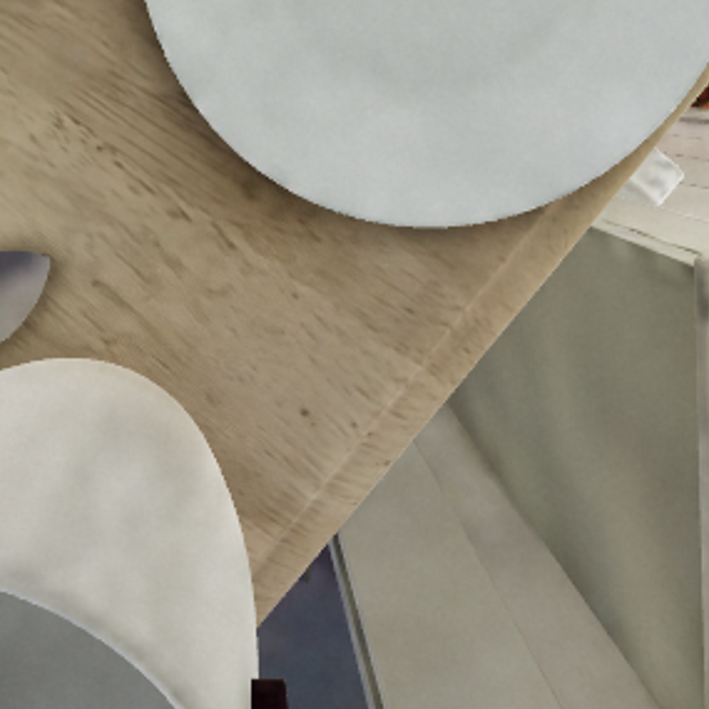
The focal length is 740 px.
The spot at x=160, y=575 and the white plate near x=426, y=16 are 17.5 centimeters apart.
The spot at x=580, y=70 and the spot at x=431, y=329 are 9.3 centimeters apart.
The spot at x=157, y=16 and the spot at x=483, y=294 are 13.7 centimeters apart.
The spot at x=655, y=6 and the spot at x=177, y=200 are 15.3 centimeters apart.
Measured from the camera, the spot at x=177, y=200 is 22.5 centimeters away.
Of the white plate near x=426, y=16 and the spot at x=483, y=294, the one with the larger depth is the spot at x=483, y=294.
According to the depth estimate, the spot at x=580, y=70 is 22.3 centimeters from the camera.
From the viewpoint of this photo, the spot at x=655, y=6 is 21.7 centimeters away.
